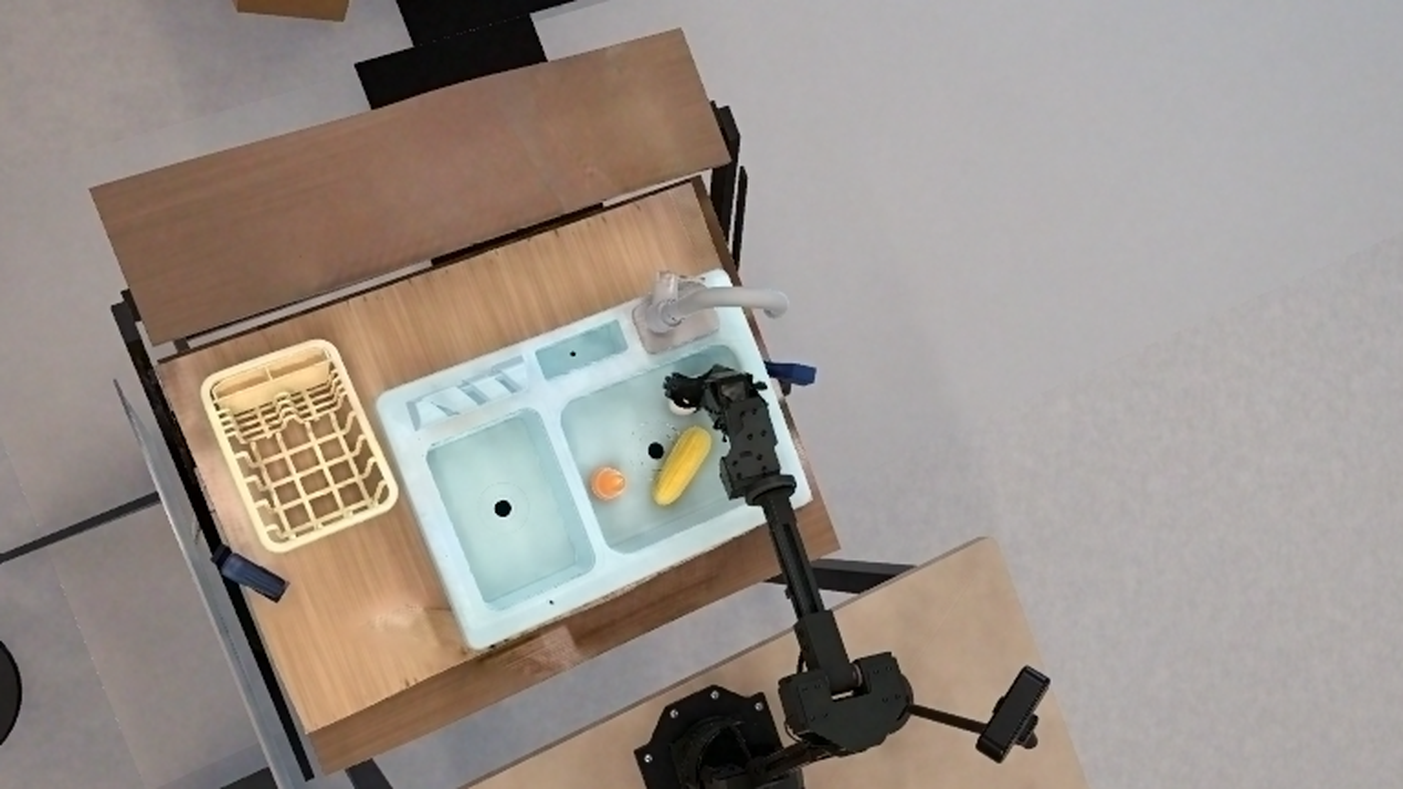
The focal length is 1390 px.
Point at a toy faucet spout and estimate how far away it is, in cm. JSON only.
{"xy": [700, 300], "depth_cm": 126.6}
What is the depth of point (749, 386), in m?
1.305
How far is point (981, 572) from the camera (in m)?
1.634
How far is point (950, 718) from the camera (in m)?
1.419
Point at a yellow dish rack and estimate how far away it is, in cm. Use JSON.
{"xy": [309, 371], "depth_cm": 133.7}
